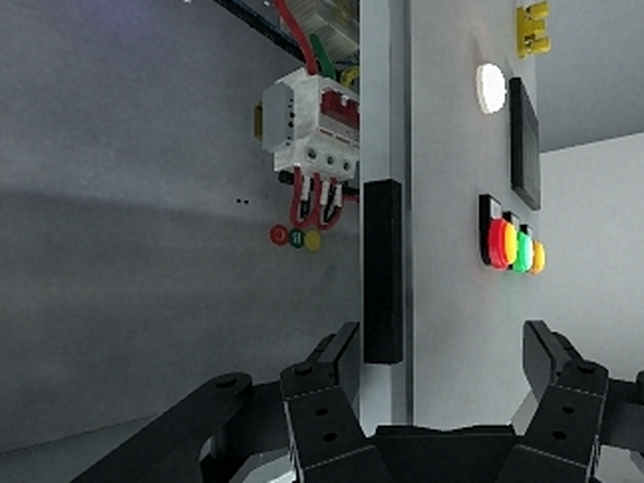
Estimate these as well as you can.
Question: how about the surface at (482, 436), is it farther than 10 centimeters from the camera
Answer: No

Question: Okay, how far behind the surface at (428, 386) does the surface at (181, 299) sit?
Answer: 19.3 centimeters

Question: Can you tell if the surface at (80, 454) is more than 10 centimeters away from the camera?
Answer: Yes

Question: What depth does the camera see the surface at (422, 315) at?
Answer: 13.0 centimeters

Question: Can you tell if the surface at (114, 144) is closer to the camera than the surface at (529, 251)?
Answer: No

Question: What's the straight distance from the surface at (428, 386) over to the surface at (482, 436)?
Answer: 6.4 centimeters

